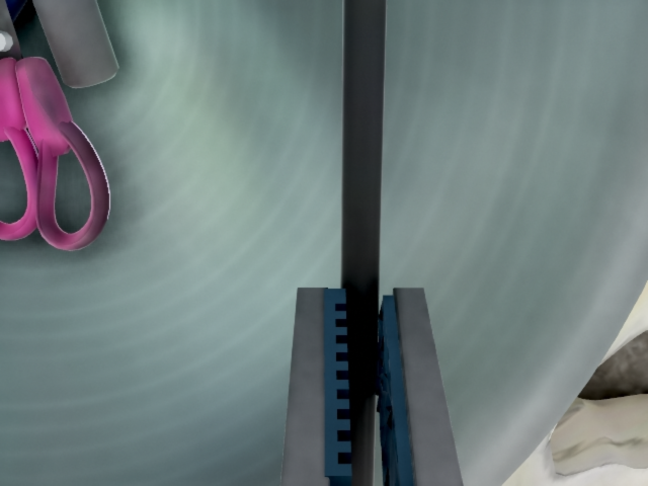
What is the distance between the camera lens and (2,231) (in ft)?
0.816

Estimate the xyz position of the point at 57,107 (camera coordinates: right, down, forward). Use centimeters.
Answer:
(-8.6, -4.4, 23.3)

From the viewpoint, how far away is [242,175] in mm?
248

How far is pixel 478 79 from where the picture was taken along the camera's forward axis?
0.204 metres

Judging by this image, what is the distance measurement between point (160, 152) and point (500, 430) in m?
0.151

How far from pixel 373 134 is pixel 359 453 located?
6.6 cm

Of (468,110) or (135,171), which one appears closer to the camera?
(468,110)

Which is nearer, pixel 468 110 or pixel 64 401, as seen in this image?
pixel 468 110

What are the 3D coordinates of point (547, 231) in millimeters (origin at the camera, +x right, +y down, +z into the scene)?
(59, -3, 192)

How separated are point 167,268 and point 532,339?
12.8cm

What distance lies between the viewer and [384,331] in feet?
0.427

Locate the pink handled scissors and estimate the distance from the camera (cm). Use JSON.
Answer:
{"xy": [36, 92], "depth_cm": 23.2}

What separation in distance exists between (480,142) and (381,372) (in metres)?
0.095

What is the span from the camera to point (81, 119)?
269 millimetres

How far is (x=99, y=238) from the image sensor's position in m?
0.262

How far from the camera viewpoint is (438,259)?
0.697 ft

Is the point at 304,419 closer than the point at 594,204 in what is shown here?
Yes

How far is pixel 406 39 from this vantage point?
8.49 inches
